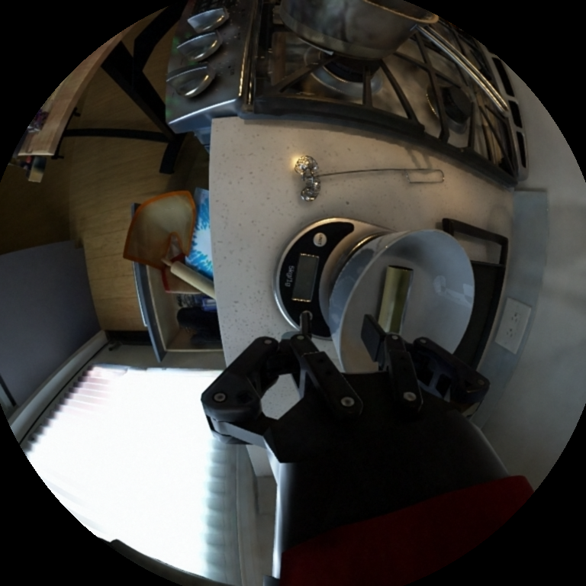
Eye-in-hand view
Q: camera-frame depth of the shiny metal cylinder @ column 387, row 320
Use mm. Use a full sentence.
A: Judging by eye, the shiny metal cylinder @ column 387, row 320 is 220 mm from the camera.
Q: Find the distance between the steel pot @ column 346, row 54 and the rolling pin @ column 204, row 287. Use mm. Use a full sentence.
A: As the crow flies, the steel pot @ column 346, row 54 to the rolling pin @ column 204, row 287 is 837 mm.
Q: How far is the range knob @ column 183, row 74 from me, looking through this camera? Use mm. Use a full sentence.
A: The image puts the range knob @ column 183, row 74 at a depth of 126 mm.
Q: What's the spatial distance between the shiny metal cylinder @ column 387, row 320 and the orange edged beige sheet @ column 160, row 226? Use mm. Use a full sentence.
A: The orange edged beige sheet @ column 160, row 226 lies at a distance from the shiny metal cylinder @ column 387, row 320 of about 950 mm.
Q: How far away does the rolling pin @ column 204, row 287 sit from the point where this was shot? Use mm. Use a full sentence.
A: The distance between the camera and the rolling pin @ column 204, row 287 comes out to 813 mm.
